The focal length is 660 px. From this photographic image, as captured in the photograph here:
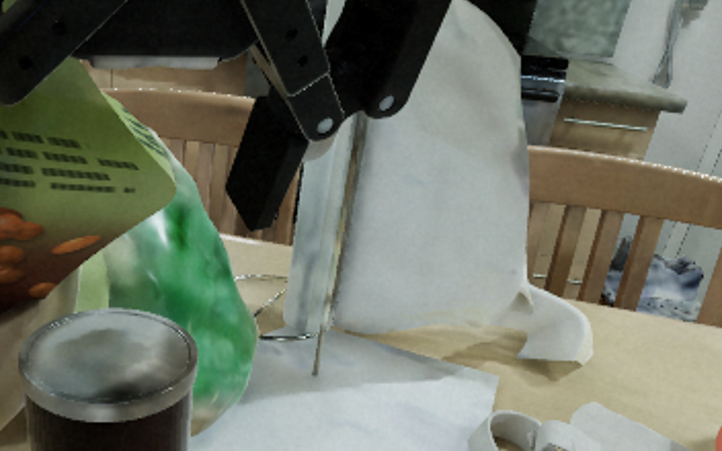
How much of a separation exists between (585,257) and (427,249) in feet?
4.80

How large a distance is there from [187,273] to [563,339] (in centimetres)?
32.4

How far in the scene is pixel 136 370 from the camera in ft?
0.64

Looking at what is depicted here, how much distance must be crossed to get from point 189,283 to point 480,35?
239 mm

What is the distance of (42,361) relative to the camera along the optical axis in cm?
19.0

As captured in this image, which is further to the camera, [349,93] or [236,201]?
[236,201]

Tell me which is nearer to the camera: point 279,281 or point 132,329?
point 132,329

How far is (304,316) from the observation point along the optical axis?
1.791 feet

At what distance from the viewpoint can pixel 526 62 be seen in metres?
1.65

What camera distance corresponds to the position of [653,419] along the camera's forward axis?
1.761ft

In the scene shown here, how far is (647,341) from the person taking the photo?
66.3 centimetres

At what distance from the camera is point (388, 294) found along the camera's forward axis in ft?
1.83

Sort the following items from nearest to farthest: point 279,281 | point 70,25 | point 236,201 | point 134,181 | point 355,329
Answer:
point 70,25 → point 236,201 → point 134,181 → point 355,329 → point 279,281

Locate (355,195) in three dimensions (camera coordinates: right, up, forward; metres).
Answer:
(-0.006, 0.022, 0.534)

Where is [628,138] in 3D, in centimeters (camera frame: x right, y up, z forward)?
(64.9, 20.6, 178.2)

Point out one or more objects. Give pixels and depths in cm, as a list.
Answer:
- chair [686, 195]: 87.3 cm

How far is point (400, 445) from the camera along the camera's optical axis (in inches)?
17.30

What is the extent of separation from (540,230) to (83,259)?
692mm
